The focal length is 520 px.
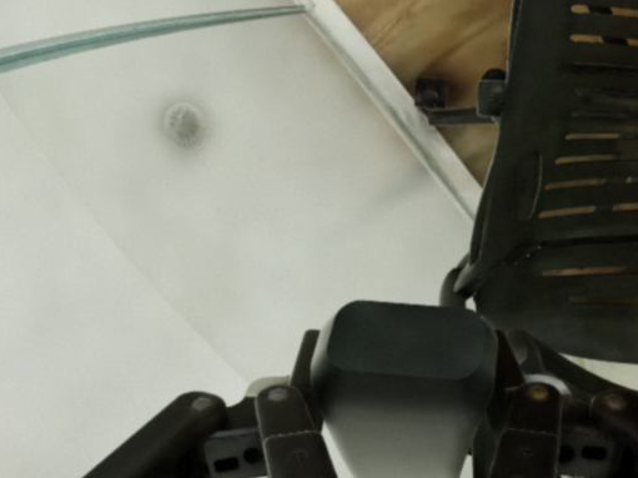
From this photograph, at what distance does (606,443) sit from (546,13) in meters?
0.327

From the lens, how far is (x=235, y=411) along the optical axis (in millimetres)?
125

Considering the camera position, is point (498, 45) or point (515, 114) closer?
point (515, 114)

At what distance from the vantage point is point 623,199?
1.331ft

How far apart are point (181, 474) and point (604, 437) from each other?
103 mm

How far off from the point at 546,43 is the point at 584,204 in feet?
0.494

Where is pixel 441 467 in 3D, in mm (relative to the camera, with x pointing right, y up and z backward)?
(42, -82, -169)

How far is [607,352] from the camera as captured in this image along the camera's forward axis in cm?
45.5

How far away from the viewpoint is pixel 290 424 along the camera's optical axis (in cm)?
11.0

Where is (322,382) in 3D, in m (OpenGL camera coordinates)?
(0.000, -0.035, -0.123)

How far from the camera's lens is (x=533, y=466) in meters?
0.083

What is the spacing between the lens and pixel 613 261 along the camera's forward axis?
1.432 ft

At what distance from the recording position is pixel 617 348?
1.487 feet

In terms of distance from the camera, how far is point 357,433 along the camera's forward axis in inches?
5.70

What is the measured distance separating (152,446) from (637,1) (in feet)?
1.396

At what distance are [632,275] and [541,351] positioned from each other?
173mm

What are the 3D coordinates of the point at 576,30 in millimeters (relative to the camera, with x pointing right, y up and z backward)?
(194, 161, -339)

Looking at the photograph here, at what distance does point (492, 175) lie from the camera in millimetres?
400

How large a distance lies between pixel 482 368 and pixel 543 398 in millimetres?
17
